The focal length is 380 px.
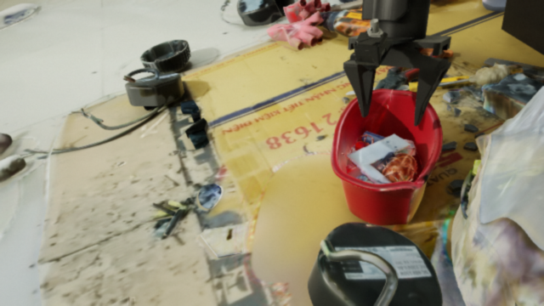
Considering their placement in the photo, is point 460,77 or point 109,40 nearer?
point 460,77

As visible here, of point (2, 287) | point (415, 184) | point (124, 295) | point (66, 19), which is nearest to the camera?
point (415, 184)

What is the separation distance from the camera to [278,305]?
41.8 centimetres

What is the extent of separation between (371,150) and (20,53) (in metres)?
1.443

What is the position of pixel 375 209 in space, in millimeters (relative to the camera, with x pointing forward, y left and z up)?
(439, -121, -66)

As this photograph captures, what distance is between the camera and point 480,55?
709 mm

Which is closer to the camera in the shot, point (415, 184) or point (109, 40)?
point (415, 184)

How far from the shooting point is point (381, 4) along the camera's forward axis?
15.86 inches

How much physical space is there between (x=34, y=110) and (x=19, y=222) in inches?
17.74

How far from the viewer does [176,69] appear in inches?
37.55

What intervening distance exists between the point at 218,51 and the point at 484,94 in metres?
0.669

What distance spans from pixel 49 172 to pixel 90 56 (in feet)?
2.006

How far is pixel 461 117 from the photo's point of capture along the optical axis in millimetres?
585

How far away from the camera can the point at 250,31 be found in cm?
107.5

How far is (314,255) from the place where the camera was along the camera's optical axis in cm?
45.3

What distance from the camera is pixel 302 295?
0.420m

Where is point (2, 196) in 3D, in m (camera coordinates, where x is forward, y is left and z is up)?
(0.712, 0.511, -0.083)
